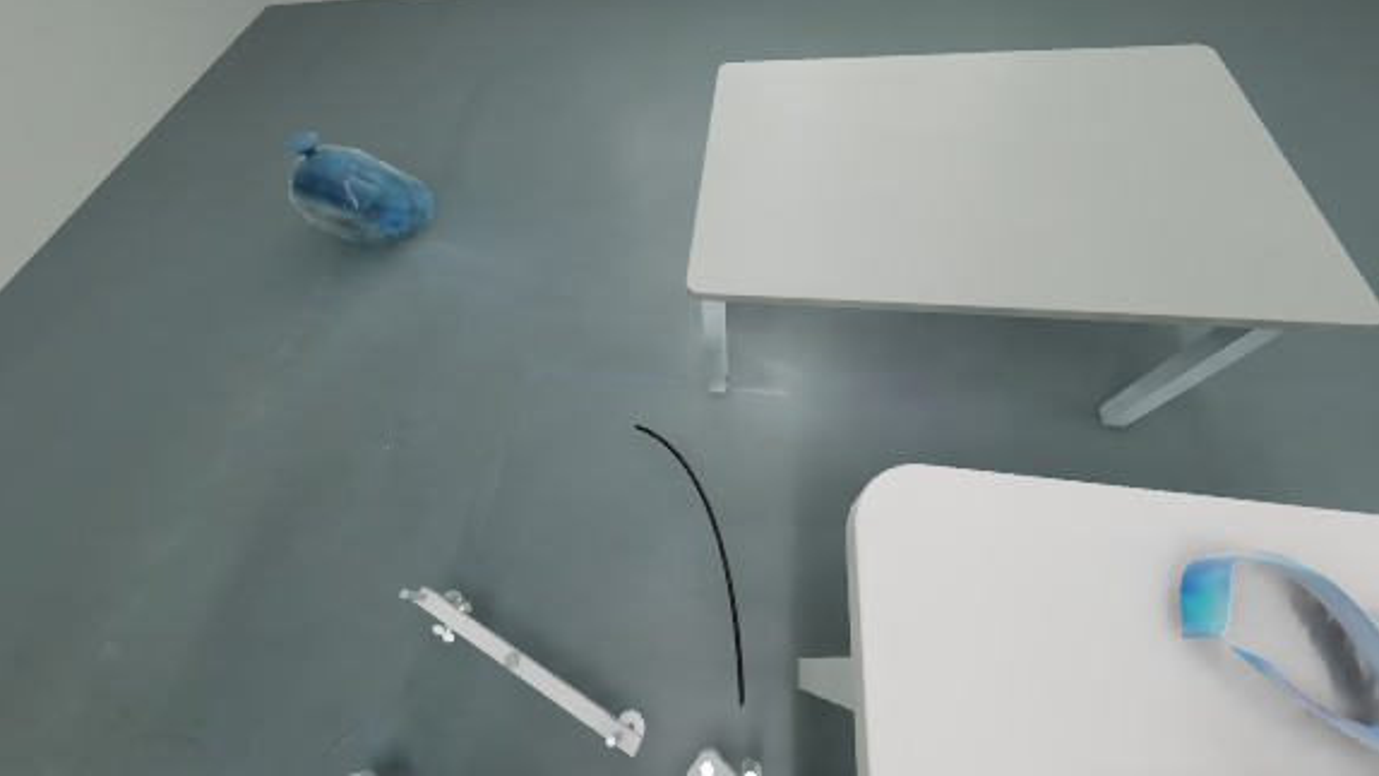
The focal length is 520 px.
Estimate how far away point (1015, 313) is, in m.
0.67
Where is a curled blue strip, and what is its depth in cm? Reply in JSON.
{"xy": [1200, 616], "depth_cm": 19.3}
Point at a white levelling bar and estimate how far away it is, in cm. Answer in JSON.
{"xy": [472, 630], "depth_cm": 82.9}
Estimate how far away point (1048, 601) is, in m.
0.21
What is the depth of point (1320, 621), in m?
0.20
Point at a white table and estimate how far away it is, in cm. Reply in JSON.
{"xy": [1005, 186], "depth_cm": 75.8}
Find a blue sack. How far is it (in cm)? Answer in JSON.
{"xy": [344, 210], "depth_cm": 130.8}
